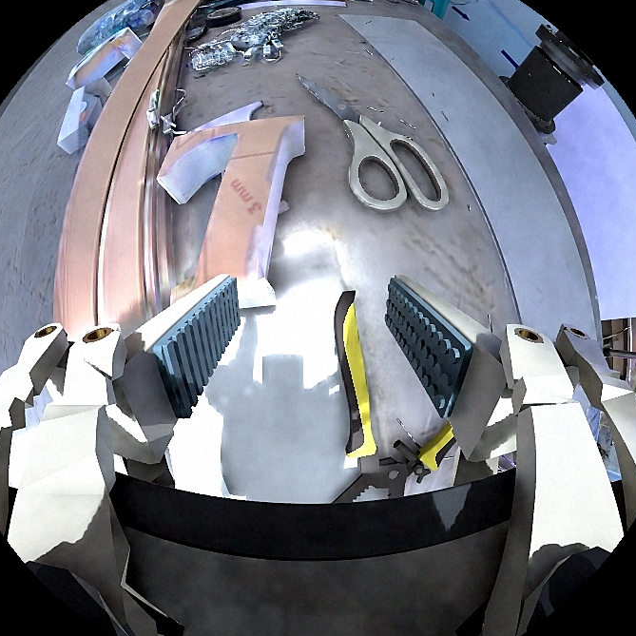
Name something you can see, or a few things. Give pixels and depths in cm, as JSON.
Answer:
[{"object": "cream-handled scissors", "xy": [363, 133], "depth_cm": 17.0}, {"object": "long grey board", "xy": [482, 132], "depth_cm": 18.4}, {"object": "long brown plank", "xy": [84, 272], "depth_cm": 13.3}]

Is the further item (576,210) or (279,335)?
(576,210)

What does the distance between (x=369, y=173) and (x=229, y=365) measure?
0.172m

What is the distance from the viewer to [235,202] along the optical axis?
0.420 feet

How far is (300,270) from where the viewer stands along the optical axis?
16.9 cm

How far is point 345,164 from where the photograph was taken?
0.577 feet

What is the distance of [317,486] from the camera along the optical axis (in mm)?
159

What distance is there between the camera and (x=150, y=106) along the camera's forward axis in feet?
0.447

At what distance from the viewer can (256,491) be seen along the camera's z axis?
0.157 meters

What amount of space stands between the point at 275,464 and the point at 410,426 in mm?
98

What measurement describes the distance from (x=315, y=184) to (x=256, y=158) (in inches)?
2.17

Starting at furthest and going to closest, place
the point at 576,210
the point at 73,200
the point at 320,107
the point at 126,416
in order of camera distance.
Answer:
the point at 576,210, the point at 320,107, the point at 73,200, the point at 126,416

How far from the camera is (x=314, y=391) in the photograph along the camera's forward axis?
0.538 feet

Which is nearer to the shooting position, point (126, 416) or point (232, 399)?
point (126, 416)

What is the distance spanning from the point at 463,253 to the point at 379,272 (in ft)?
0.239

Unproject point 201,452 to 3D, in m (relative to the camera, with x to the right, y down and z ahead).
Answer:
(-0.078, 0.090, 0.146)

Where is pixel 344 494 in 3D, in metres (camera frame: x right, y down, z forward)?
(0.019, 0.124, 0.154)

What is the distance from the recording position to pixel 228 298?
0.275 feet
